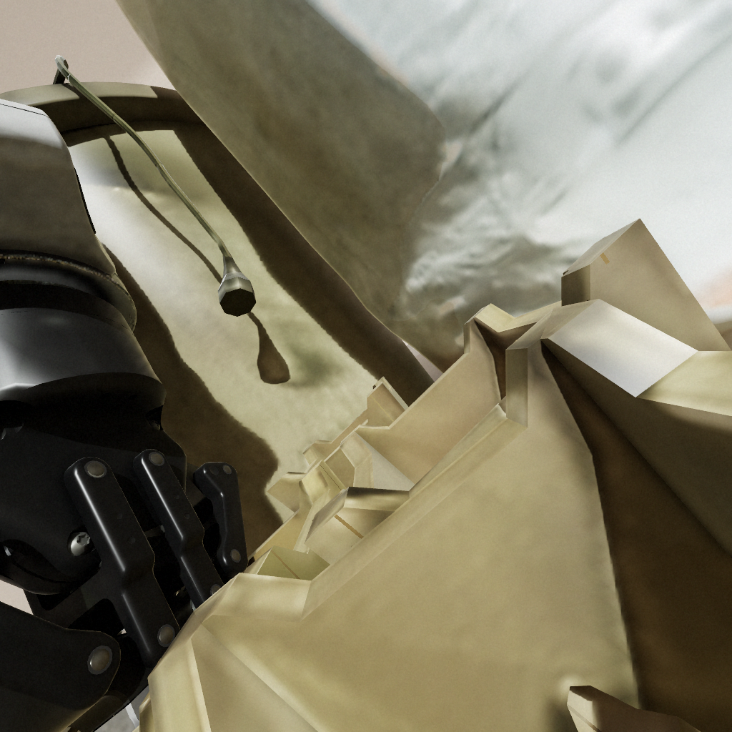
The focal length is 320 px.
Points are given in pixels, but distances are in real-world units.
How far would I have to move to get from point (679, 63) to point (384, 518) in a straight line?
17 centimetres
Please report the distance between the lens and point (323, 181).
It's roughly 21 centimetres from the lens.
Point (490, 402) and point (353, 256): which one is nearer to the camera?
Point (490, 402), I think.
